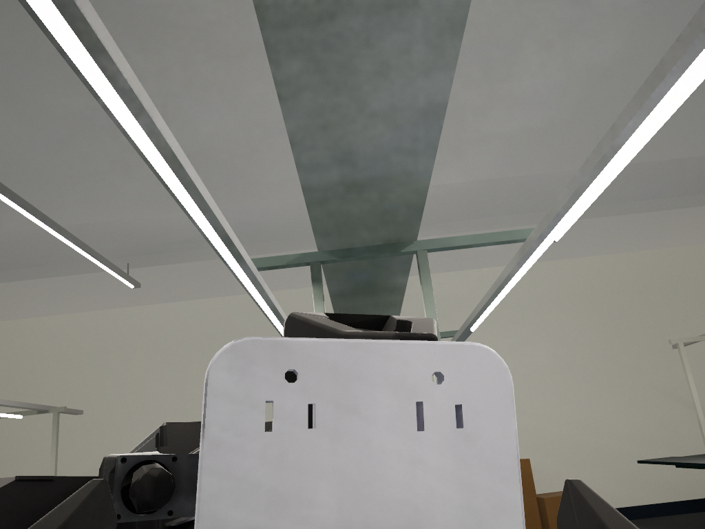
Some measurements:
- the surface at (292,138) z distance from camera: 134 centimetres.
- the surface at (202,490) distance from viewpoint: 16 centimetres.
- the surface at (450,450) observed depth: 17 centimetres.
